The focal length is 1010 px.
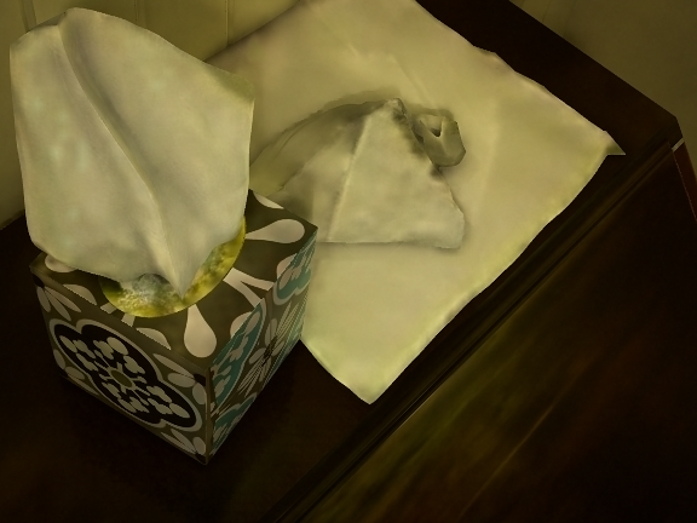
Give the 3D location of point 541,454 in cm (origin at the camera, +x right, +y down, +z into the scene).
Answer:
(14.1, 14.1, 73.8)

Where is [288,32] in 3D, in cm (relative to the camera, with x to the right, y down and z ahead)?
(-4.9, -18.6, 82.3)

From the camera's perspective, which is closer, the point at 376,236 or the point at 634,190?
the point at 376,236

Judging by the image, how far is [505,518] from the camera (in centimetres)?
71.9

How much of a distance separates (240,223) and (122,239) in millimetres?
68

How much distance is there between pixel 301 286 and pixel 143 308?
0.107 m

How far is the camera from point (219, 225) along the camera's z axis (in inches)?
21.32

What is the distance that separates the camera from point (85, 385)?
2.047 ft

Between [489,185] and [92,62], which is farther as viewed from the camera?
[489,185]

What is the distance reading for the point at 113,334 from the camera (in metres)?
0.535

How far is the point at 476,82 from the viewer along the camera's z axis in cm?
81.6

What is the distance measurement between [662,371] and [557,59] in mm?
270

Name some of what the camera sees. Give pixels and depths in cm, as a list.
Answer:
- crumpled white cloth (311,168): 71.0 cm

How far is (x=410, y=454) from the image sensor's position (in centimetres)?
66.0

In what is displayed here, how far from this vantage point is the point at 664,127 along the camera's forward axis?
816mm

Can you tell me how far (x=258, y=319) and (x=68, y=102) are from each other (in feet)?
0.502

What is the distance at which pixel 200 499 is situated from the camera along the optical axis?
60.7 centimetres
